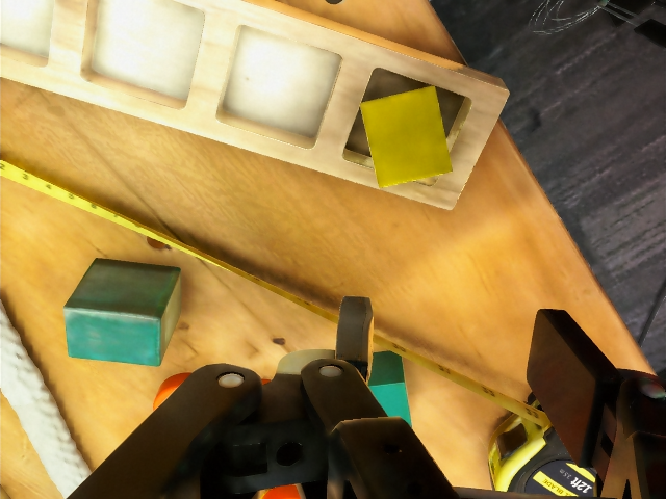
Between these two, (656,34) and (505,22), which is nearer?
(656,34)

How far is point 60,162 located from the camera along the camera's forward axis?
0.27m

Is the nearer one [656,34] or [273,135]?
[273,135]

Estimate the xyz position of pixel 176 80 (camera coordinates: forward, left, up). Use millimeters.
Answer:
(244, 60, 65)

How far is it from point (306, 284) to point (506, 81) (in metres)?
0.93

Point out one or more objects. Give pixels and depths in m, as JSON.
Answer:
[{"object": "square yellow block", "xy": [414, 116], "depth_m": 0.231}, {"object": "teal block", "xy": [150, 294], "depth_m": 0.272}]

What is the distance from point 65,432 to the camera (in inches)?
13.26

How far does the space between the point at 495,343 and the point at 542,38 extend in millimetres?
906

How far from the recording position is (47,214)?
10.96 inches

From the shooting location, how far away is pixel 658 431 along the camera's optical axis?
10.8 centimetres

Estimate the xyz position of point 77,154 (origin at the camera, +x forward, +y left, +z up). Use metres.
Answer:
(0.263, 0.106, 0.040)

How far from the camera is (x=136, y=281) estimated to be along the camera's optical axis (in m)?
0.28

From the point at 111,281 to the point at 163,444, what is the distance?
0.633 ft

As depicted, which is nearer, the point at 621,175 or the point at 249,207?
the point at 249,207

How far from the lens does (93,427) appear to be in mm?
347

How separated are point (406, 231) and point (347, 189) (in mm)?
33

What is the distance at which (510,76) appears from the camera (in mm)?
1108

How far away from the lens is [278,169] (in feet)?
0.87
